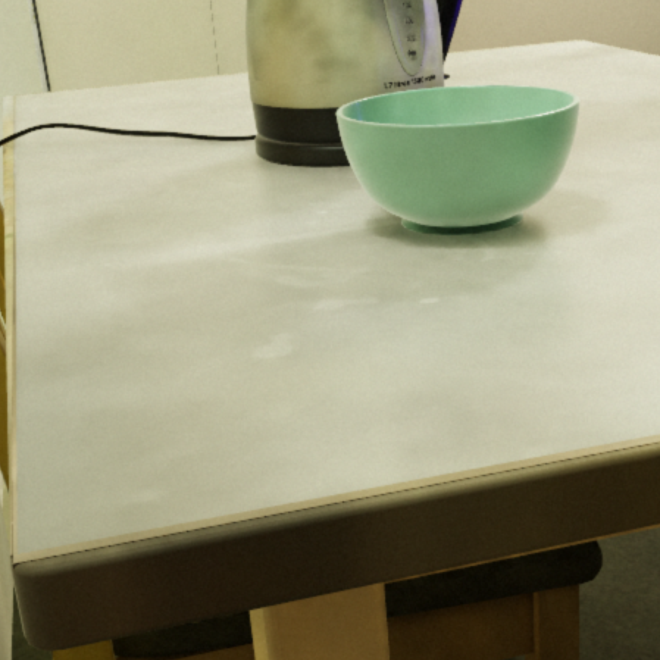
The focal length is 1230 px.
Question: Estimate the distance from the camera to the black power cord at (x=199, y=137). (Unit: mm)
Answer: around 1117 mm

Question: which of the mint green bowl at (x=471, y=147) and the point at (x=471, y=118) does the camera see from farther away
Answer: the point at (x=471, y=118)

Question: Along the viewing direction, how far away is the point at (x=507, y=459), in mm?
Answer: around 445 mm

